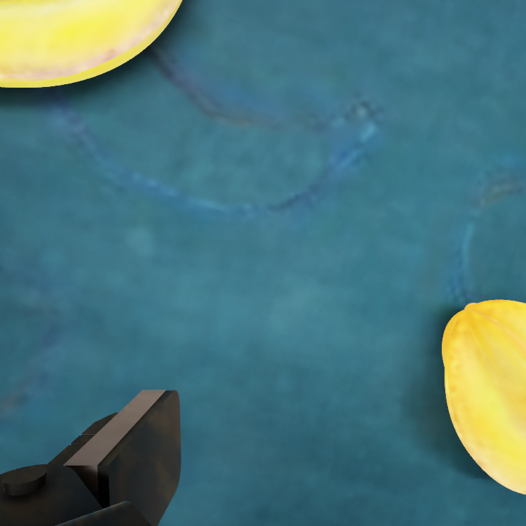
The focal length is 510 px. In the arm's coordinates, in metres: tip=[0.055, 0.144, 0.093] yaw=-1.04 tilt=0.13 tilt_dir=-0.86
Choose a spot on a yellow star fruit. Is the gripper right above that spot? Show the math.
Yellow star fruit: at (523, 421)
Spot straight below the gripper: (307, 321)
Offset right in the picture ~ 0.086 m
Offset up in the picture ~ -0.035 m
Picture right, in the arm's axes = (cos(yaw), sin(yaw)) = (cos(-1.04), sin(-1.04)) = (0.506, -0.862)
Picture up, in the arm's axes = (-sin(yaw), cos(yaw)) = (0.862, 0.506)
Move = offset right * picture right + offset up * picture up = 0.086 * (0.506, -0.862) + (-0.035) * (0.862, 0.506) = (0.013, -0.092) m
Target = tip + move = (0.055, 0.144) + (0.013, -0.092) = (0.068, 0.052) m
Length of the move = sqrt(0.013**2 + (-0.092)**2) = 0.093 m
Lined up (within 0.02 m)? 0.093 >= 0.02, so no
